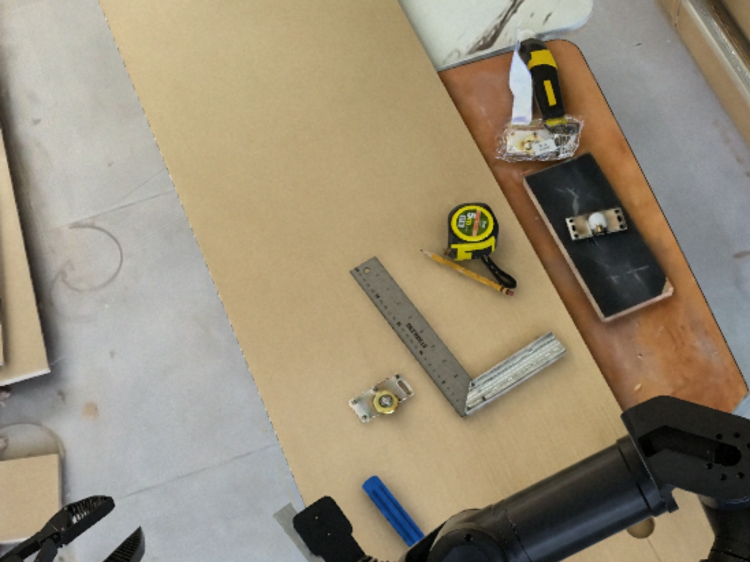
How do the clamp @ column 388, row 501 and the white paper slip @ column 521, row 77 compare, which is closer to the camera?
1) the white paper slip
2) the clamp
2)
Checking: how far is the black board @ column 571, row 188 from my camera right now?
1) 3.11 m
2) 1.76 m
2)
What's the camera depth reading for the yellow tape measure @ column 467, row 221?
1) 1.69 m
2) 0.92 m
1)
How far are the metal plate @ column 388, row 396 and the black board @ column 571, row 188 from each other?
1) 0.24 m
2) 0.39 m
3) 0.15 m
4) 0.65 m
2)
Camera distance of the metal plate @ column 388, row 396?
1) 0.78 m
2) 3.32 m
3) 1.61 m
3)
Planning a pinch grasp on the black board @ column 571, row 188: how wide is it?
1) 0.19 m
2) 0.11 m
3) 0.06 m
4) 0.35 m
2)
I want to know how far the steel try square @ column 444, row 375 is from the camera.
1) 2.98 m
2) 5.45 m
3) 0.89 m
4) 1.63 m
4)
